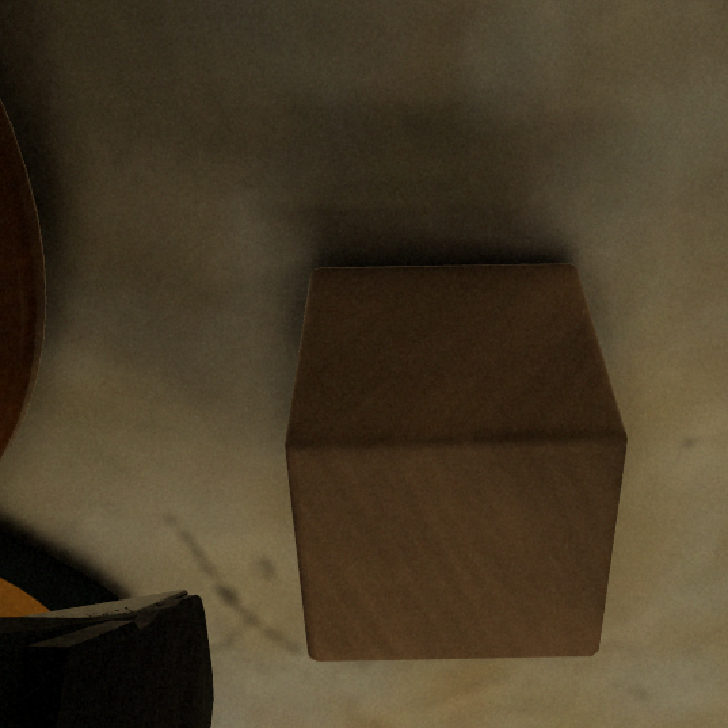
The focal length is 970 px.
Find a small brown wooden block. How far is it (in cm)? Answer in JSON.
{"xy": [462, 503], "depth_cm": 8.6}
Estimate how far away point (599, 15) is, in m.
0.09
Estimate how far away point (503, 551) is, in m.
0.09
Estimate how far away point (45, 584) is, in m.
0.13
